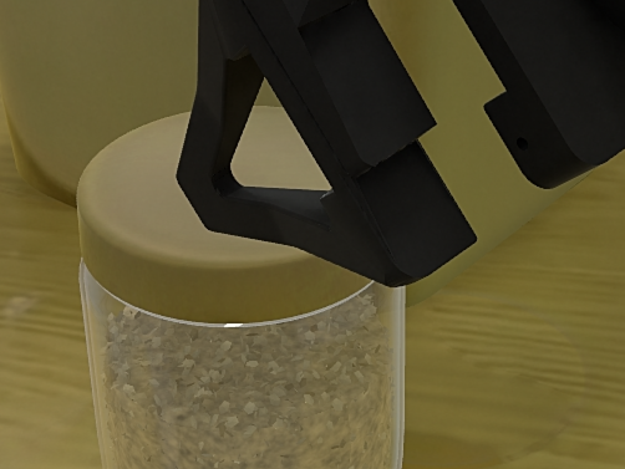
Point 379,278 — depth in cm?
31.6 cm
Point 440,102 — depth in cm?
55.4 cm
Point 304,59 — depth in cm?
30.3 cm
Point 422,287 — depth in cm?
59.5 cm
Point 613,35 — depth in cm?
31.5 cm
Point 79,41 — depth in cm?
60.0 cm
